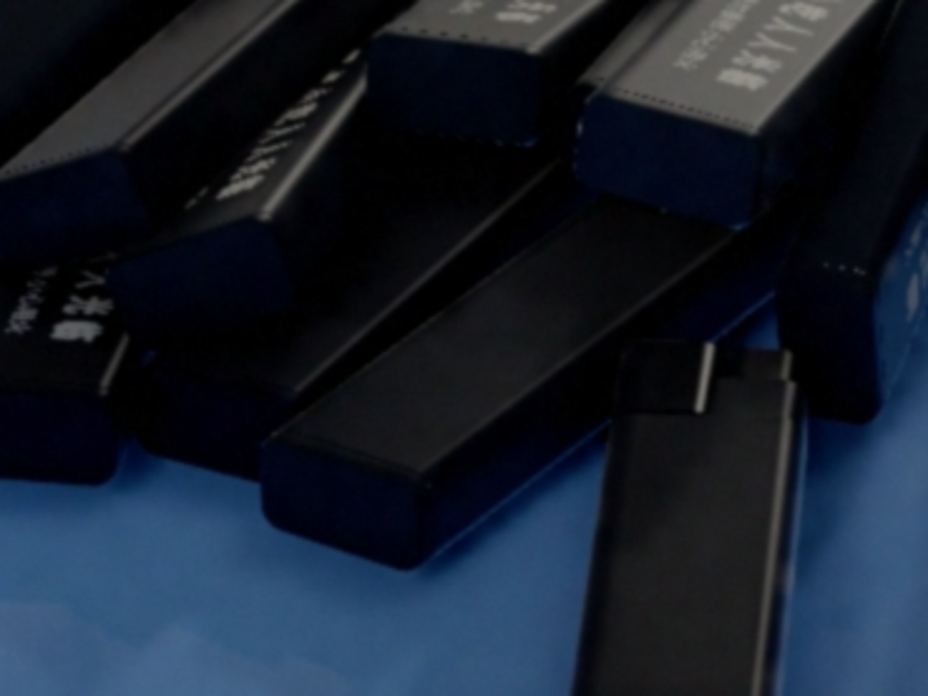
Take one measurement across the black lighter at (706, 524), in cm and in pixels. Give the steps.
Physical span ≈ 2.1 cm
Edge pixels: (596, 513), (799, 535)
Span in the image = √((799 − 596)² + (535 − 513)²) = 204 px
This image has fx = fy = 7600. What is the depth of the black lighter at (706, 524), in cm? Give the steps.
Depth = focal length × physical span / span in the image = 7600 × 2.1 / 204 = 78.2 cm
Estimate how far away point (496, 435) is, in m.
0.78
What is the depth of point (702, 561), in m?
0.76
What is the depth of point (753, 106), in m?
0.79
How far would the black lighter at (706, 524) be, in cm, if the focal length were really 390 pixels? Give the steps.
Depth = focal length × physical span / span in the image = 390 × 2.1 / 204 = 4.0 cm
